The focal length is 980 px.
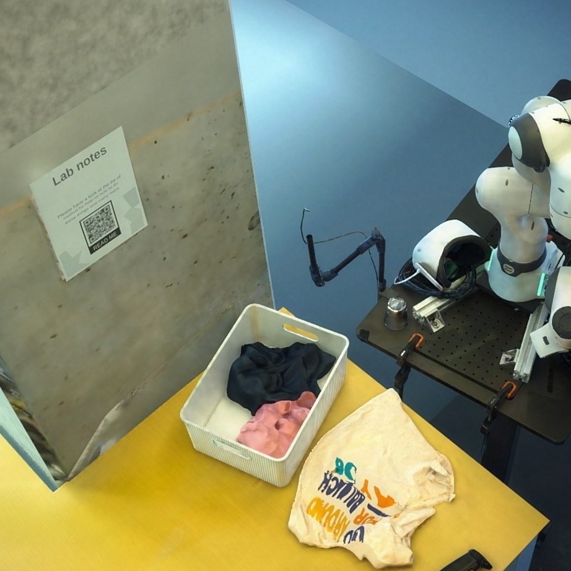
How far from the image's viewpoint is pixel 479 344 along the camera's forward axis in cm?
250.4

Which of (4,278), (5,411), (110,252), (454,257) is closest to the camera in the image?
(4,278)

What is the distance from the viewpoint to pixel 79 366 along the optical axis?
2.199m

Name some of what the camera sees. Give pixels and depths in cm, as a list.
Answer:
- white rounded shell [453, 236]: 254.0 cm
- steel cup [396, 305]: 252.8 cm
- white plastic bin [212, 410]: 249.7 cm
- black cloth [258, 361]: 248.4 cm

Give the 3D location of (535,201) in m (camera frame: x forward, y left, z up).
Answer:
(2.245, -0.576, 0.193)

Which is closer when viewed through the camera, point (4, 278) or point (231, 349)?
point (4, 278)

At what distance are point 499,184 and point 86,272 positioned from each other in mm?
961

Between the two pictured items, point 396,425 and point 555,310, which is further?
point 396,425

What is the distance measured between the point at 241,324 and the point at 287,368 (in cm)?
16.5

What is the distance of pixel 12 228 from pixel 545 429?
1336mm

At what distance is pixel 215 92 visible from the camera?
2021 mm

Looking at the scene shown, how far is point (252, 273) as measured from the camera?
2513 mm

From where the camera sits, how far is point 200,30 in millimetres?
1890

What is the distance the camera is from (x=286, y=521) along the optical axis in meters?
2.315

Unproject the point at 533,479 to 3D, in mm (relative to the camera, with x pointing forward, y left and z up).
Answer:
(3192, -814, -635)

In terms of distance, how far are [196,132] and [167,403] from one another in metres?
0.809

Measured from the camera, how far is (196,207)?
7.184 feet

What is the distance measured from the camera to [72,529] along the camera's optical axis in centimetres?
234.6
